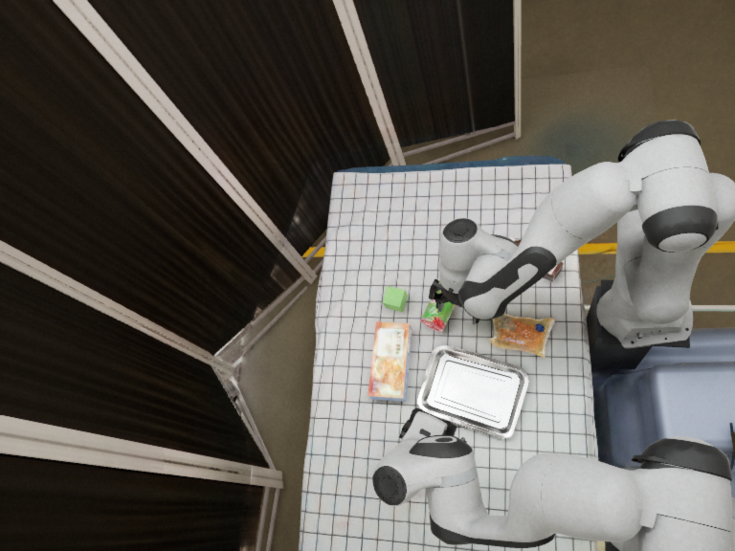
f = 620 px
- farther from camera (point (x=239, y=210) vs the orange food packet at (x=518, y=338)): point (x=239, y=210)
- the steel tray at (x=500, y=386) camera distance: 1.58 m
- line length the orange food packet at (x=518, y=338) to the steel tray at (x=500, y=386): 0.13 m
